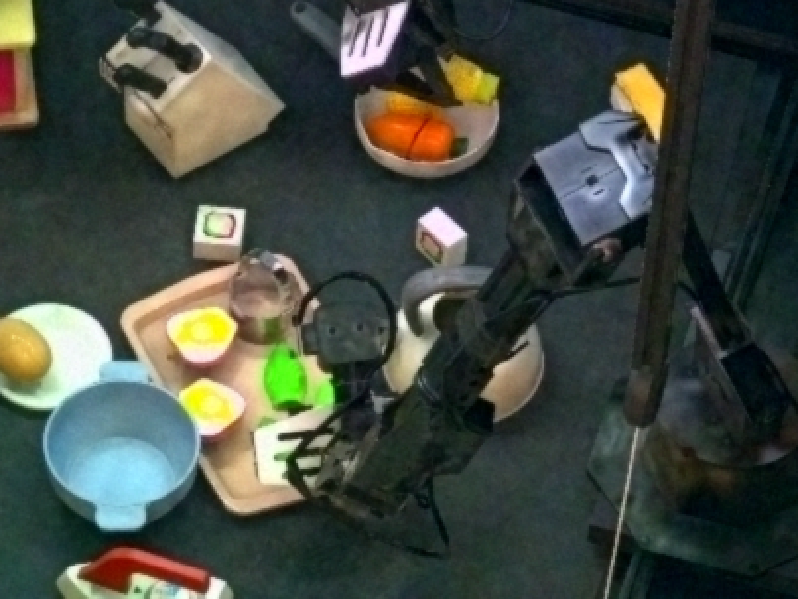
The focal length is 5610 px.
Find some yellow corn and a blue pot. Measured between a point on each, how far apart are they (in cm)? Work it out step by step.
Yellow corn: pixel (483, 93), depth ≈ 447.8 cm
Blue pot: pixel (121, 426), depth ≈ 430.9 cm
Offset in the image plane ≈ 37.5 cm
Depth offset = 447.8 - 430.9 = 16.9 cm
Distance = √(offset in the image plane² + depth offset²) = √(37.5² + 16.9²) = 41.1 cm
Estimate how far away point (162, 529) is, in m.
4.264
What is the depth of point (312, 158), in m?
4.501
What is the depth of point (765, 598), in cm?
426.2
